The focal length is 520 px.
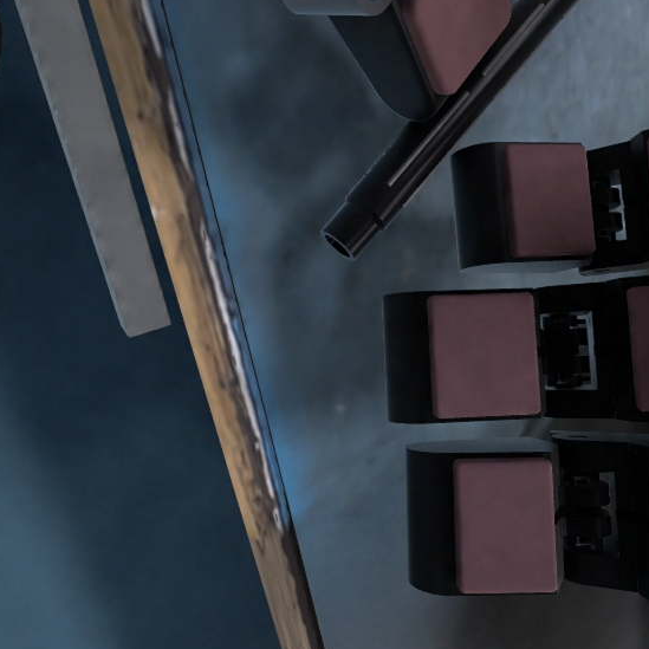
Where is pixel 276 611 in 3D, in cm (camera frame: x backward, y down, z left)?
(-15.9, 8.6, 1.5)

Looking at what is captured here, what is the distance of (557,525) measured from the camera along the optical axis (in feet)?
0.331

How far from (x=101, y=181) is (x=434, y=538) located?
19.4cm

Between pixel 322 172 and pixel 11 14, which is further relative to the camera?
pixel 11 14

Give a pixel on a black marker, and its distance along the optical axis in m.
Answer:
(536,4), 0.108 m

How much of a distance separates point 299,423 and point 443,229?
68 mm

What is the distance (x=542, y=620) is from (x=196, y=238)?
0.740 ft

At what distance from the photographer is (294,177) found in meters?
0.123

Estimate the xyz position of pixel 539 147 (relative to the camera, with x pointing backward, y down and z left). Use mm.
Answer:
(-108, -37, -45)

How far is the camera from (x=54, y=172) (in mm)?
738

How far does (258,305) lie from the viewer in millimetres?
127

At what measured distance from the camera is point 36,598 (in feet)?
2.878

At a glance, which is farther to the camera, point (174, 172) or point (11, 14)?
point (11, 14)

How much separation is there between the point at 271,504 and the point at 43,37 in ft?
0.623

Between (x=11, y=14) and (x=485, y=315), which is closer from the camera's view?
(x=485, y=315)

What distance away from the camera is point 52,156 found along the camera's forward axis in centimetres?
73.2

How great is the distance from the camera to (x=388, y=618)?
18.0cm

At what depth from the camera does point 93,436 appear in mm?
857
